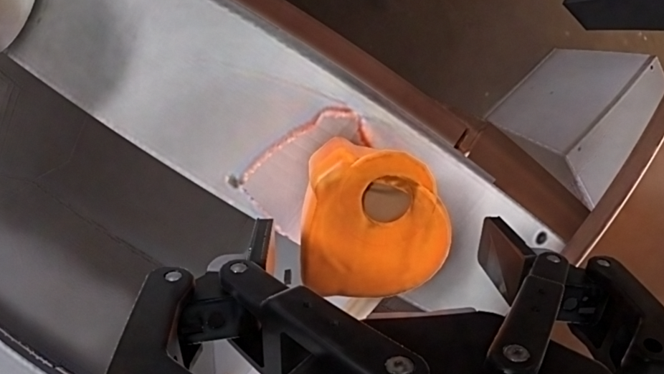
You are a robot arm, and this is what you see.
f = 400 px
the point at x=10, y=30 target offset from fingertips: 6.9 in to the left / 3.7 in up / 0.2 in forward.
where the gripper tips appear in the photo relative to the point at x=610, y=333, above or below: Above.
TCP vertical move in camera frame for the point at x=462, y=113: Up.
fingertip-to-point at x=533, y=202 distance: 4.5 in.
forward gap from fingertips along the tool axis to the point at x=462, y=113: 3.3 in.
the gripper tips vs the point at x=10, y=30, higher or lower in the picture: Lower.
